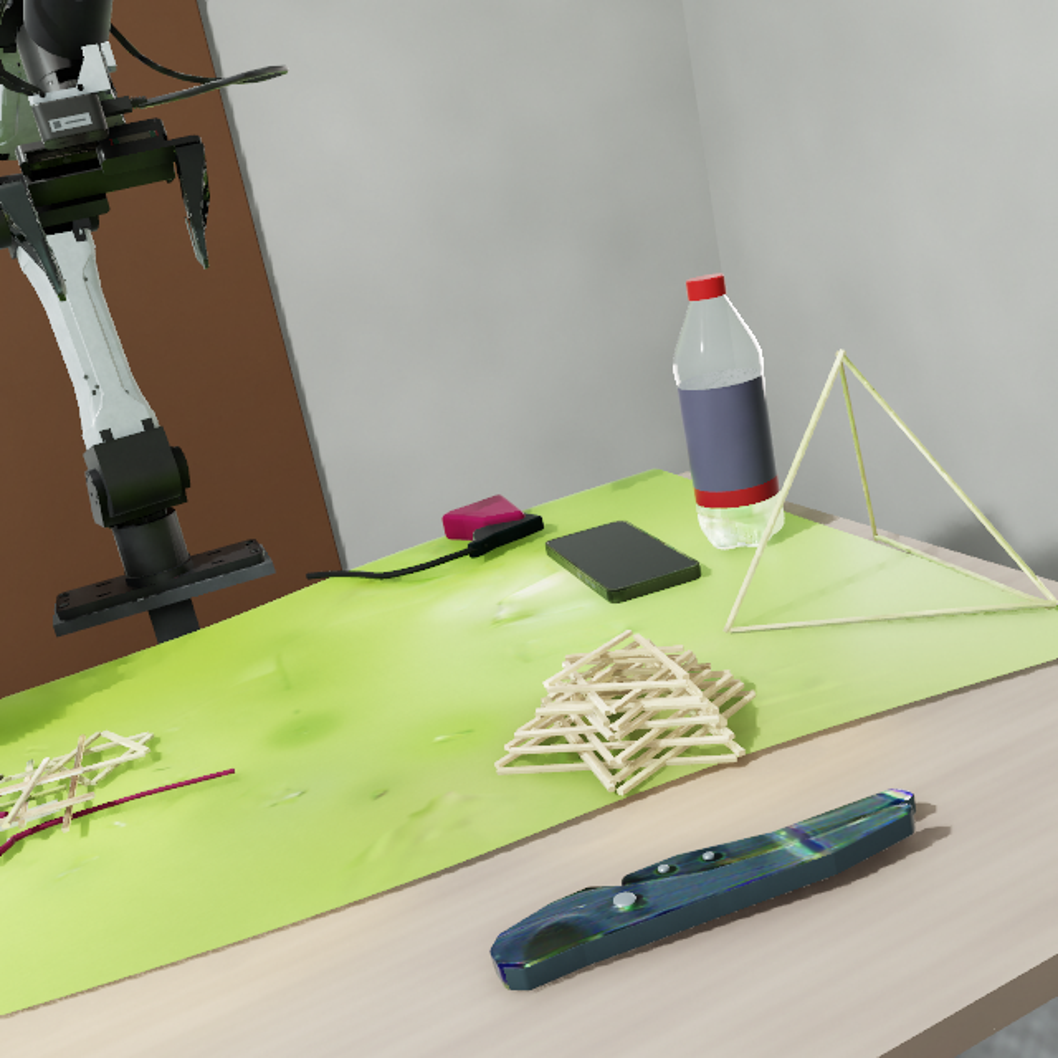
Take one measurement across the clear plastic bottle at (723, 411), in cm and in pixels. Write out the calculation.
True size ≈ 19.4 cm
Edges: (708, 299), (743, 545)
Apparent size = √((743 − 708)² + (545 − 299)²) = 248 px
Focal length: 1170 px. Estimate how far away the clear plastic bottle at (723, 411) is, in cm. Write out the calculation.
Distance = focal length × true size ÷ apparent size = 1170 × 19.4 ÷ 248 = 91.5 cm
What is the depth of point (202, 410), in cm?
262.8
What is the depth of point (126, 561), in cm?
112.8
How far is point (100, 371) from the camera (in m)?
1.078
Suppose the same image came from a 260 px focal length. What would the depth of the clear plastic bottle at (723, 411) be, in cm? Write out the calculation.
Distance = focal length × true size ÷ apparent size = 260 × 19.4 ÷ 248 = 20.3 cm
